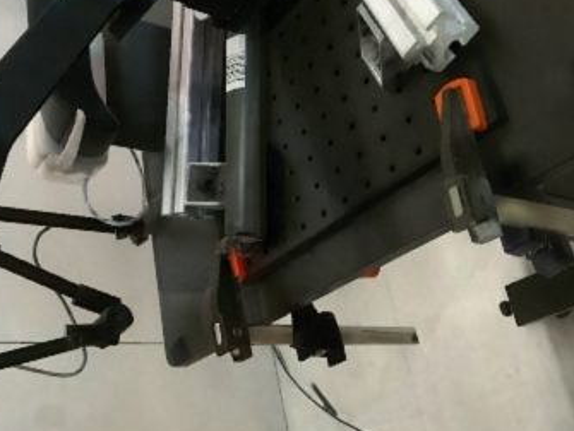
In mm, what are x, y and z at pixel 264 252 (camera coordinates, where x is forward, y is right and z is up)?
(624, -20, -32)

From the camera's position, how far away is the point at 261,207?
24.51 inches

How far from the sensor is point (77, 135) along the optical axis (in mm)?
600

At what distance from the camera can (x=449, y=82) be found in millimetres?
476

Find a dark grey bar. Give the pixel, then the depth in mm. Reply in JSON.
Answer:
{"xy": [240, 76], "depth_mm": 638}

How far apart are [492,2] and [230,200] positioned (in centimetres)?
26.6

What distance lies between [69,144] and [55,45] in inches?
7.45

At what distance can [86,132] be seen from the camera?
622mm

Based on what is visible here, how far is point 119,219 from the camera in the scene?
30.98 inches

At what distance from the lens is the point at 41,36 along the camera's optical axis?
0.438m

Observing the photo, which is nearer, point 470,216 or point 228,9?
point 470,216

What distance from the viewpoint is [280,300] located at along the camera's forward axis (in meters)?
0.619

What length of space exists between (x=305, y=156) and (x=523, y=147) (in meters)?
0.193

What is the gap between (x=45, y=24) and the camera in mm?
443

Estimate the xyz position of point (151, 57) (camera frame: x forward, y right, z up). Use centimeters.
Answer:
(76.3, -14.5, 17.0)

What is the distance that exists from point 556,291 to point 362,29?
0.778 meters
